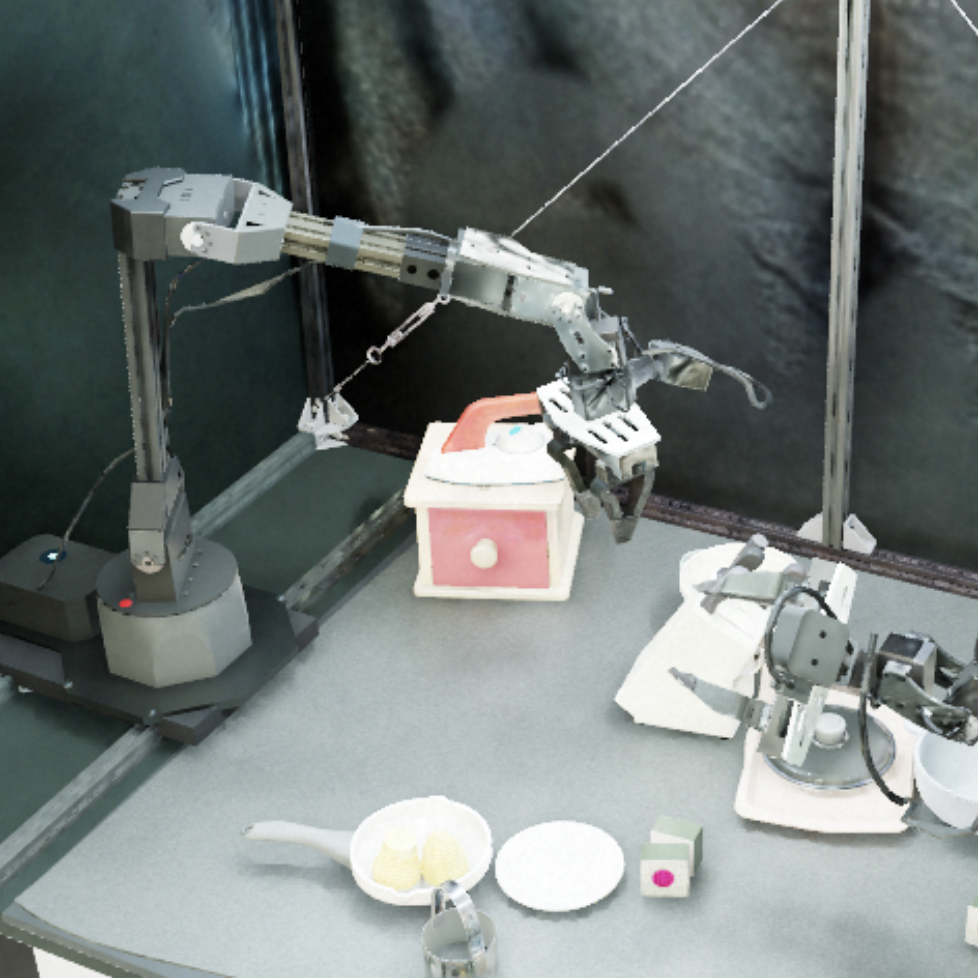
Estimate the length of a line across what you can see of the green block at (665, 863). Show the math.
True size ≈ 4.3 cm
Edges: (665, 843), (665, 897)
Size in pixels = 897 - 843 = 54 px
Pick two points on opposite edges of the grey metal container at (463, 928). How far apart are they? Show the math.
True size ≈ 5.5 cm
Edges: (423, 928), (497, 928)
Size in pixels = 497 - 423 = 74 px
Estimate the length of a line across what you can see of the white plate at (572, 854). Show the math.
True size ≈ 10.1 cm
Edges: (495, 867), (623, 867)
Size in pixels = 623 - 495 = 128 px
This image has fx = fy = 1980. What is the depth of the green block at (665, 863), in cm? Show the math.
Depth = focal length · true size / size in pixels = 1980 · 4.3 / 54 = 157.7 cm
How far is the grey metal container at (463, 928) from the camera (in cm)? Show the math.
Depth = focal length · true size / size in pixels = 1980 · 5.5 / 74 = 147.2 cm
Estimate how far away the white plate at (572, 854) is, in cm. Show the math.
Depth = focal length · true size / size in pixels = 1980 · 10.1 / 128 = 156.2 cm
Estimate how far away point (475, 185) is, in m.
1.956
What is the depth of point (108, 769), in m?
1.663
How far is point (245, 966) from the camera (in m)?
1.489
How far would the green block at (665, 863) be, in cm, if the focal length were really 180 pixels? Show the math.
Depth = focal length · true size / size in pixels = 180 · 4.3 / 54 = 14.3 cm
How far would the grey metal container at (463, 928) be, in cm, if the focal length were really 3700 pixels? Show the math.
Depth = focal length · true size / size in pixels = 3700 · 5.5 / 74 = 275.0 cm
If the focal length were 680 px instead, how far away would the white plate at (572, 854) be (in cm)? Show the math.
Depth = focal length · true size / size in pixels = 680 · 10.1 / 128 = 53.7 cm
